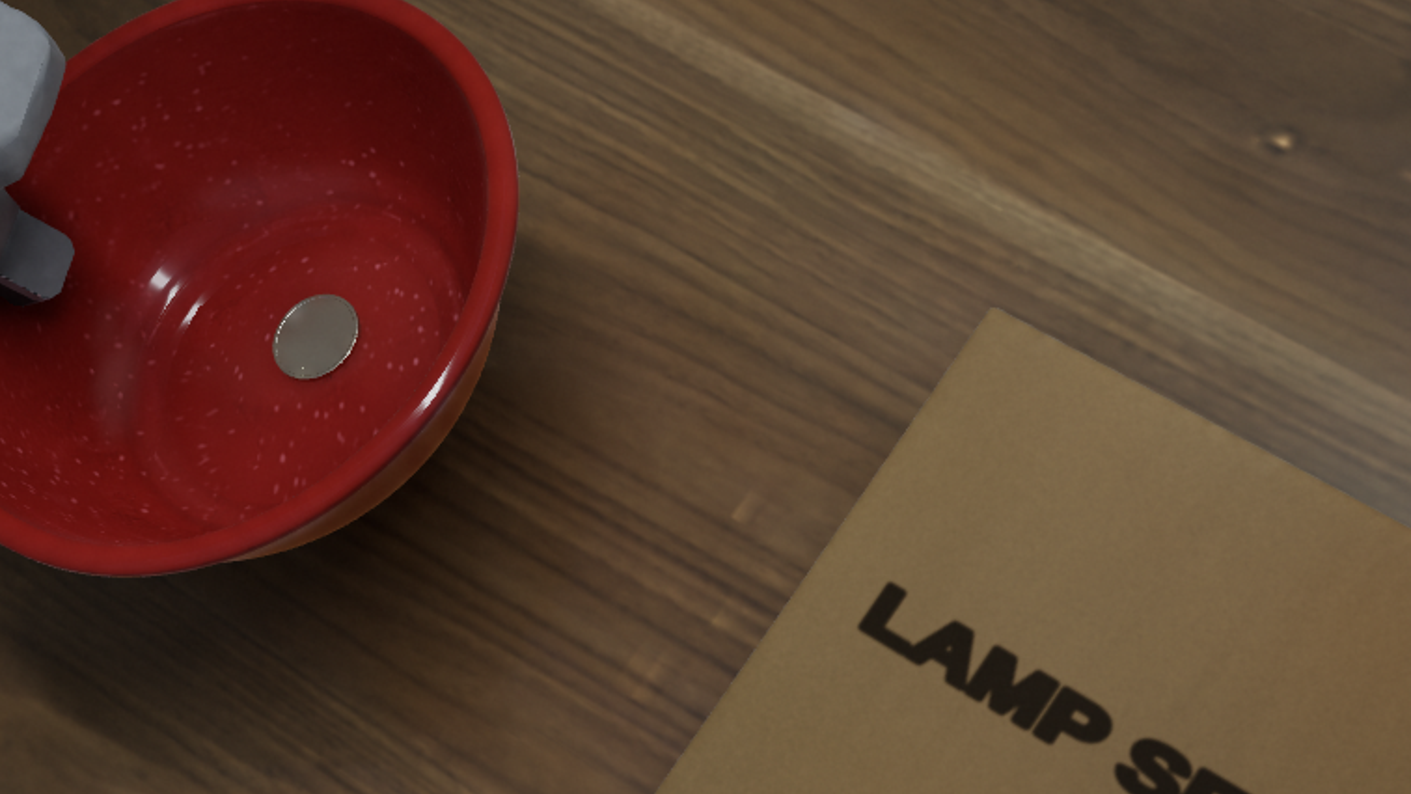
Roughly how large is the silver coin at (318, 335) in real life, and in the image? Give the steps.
Physical span ≈ 2.4 cm
Endpoints: (283, 370), (350, 304)
Apparent span = √((350 - 283)² + (370 - 304)²) = 94 px
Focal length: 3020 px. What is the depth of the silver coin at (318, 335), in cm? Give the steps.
Depth = focal length × physical span / apparent span = 3020 × 2.4 / 94 = 77.1 cm
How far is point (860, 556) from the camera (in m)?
0.644
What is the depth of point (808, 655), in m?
0.640
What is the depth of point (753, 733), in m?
0.637
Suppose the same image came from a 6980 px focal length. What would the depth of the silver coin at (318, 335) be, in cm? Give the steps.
Depth = focal length × physical span / apparent span = 6980 × 2.4 / 94 = 178.2 cm
